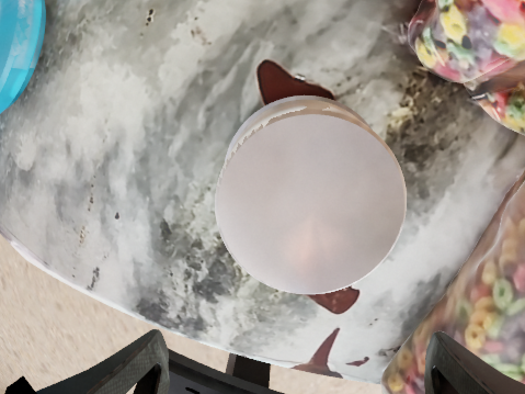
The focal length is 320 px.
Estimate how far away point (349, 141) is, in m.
0.135
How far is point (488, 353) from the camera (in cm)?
15.5
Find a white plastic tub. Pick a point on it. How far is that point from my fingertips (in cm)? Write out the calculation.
Where the fingertips would meet: pixel (293, 355), depth ≈ 9.6 cm
White plastic tub: pixel (292, 177), depth ≈ 13.8 cm
Forward = object depth − fingertip depth = 13.8 − 9.6 = 4.2 cm
Right of the fingertips ≈ -0.1 cm
Down from the fingertips ≈ -6.0 cm
Distance = √(forward² + right² + down²) = √(4.2² + (-0.1)² + (-6.0)²) = 7.3 cm
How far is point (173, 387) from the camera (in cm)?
23.6
